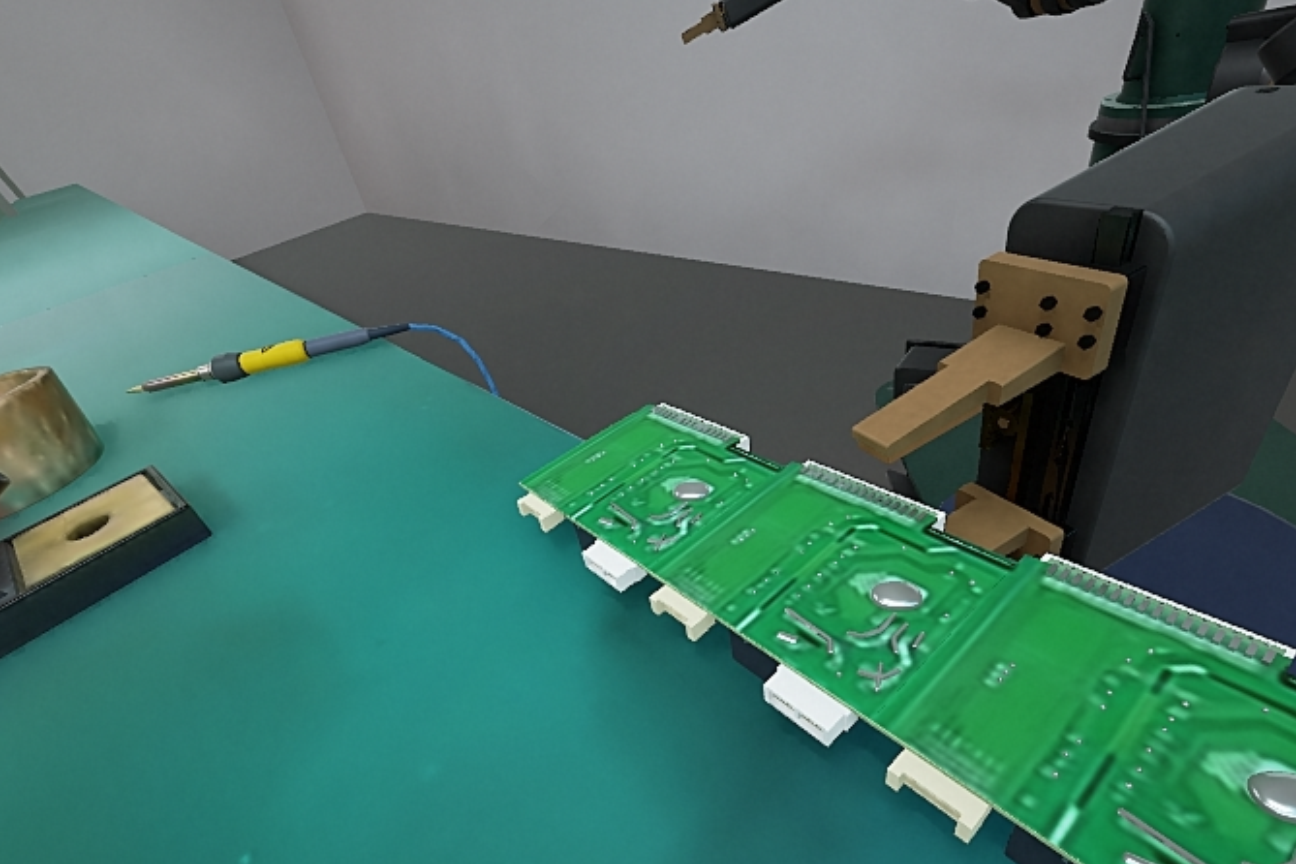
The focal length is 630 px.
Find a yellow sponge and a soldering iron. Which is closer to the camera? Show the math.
Yellow sponge: at (132, 500), depth ≈ 28.5 cm
Soldering iron: at (318, 345), depth ≈ 42.6 cm
Compare the depths: 28.5 < 42.6
Closer to the camera: yellow sponge
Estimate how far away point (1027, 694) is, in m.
0.127
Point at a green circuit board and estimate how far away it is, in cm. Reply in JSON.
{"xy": [1083, 740], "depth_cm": 11.7}
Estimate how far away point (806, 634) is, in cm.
14.9
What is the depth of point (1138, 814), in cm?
10.6
